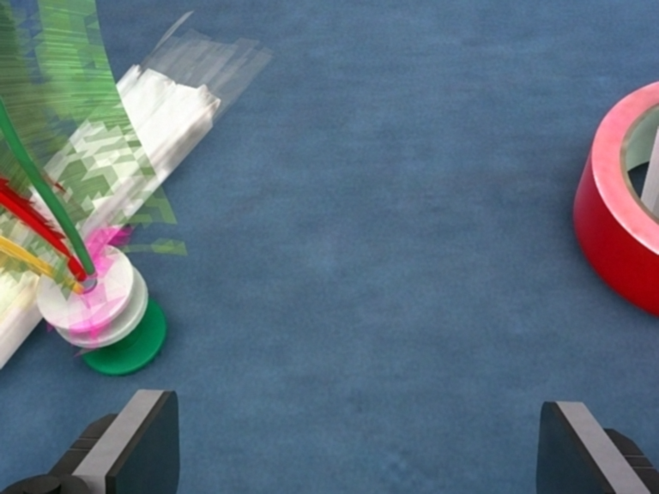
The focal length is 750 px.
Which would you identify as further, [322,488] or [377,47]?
[377,47]

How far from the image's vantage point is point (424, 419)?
0.292m

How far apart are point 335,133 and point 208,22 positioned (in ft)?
0.365

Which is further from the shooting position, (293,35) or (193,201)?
(293,35)

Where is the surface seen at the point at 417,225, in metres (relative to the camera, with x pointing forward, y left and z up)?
(0.339, -0.040, 0.009)

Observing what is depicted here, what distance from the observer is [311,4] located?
1.387 feet

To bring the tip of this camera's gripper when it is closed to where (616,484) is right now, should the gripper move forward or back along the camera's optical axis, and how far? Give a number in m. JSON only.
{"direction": "back", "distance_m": 0.039}

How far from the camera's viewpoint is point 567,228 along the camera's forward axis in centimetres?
33.2

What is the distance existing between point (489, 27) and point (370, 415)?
22.3 cm

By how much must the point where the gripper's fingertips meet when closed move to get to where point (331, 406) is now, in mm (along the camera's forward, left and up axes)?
(149, 5, -25)

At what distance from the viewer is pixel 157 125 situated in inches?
13.52

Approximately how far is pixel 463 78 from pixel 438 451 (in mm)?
193

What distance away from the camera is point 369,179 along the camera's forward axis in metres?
0.355

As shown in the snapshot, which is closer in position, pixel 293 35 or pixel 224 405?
pixel 224 405

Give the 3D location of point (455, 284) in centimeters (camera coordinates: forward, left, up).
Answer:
(32.2, -5.4, -1.6)

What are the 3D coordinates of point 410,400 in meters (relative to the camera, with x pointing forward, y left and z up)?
(0.297, -0.032, -0.061)

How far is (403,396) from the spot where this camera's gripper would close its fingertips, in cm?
15.2

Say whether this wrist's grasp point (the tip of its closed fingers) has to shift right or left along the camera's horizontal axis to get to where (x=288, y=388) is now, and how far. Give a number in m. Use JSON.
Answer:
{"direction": "left", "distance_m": 0.022}

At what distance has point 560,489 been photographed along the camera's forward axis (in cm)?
13.1

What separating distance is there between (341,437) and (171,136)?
6.15 inches

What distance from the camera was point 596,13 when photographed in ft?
1.312

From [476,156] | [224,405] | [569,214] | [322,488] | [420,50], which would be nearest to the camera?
[322,488]

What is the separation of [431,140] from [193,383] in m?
0.161

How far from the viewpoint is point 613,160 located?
0.300 meters

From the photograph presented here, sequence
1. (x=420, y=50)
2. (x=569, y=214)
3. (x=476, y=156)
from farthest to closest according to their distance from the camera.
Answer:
(x=420, y=50)
(x=476, y=156)
(x=569, y=214)

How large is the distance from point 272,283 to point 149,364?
62 millimetres

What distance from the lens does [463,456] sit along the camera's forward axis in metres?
0.283
